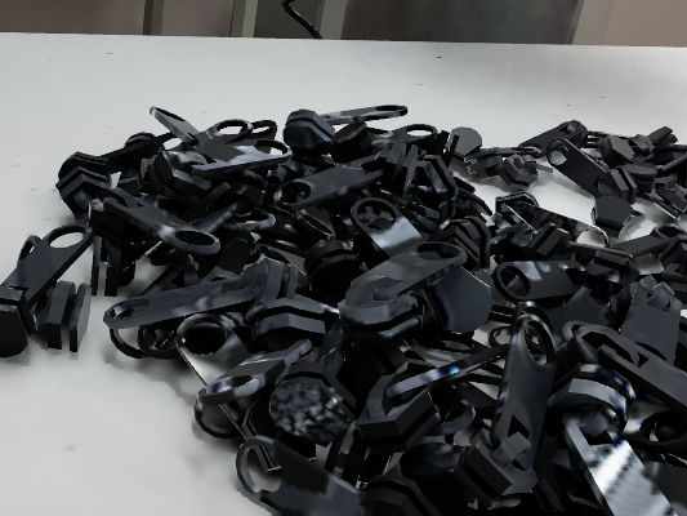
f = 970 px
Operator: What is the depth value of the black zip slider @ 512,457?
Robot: 0.129 metres
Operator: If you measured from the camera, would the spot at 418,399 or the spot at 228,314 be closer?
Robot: The spot at 418,399
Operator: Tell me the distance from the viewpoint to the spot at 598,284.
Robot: 0.193 metres
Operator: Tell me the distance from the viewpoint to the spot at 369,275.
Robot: 0.150 metres
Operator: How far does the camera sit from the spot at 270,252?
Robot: 0.209 metres
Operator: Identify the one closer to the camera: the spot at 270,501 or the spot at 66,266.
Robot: The spot at 270,501
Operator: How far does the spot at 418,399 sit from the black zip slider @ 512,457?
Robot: 0.015 metres
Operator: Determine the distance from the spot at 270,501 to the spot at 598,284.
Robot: 0.088 metres
